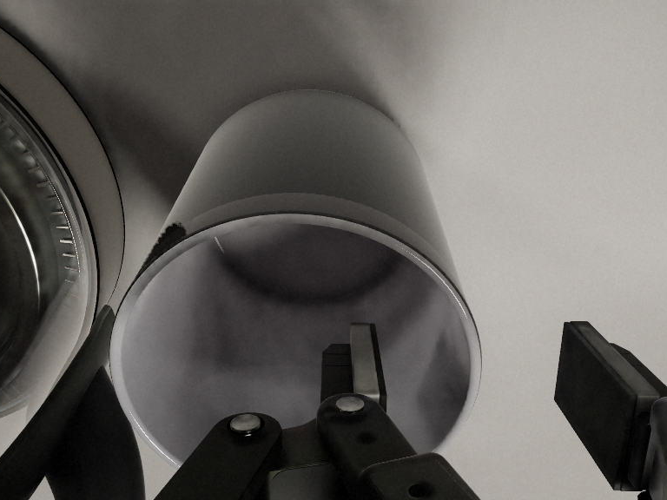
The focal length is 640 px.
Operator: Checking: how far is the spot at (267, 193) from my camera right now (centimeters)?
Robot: 14.2 cm.
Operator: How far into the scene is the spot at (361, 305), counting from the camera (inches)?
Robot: 9.6 in.
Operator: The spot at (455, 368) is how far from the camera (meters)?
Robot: 0.165 m.
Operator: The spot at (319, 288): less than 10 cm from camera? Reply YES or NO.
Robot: NO.
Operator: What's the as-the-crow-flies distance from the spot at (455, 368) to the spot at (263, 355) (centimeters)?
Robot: 7.8 cm.
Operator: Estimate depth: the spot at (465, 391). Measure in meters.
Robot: 0.156 m.
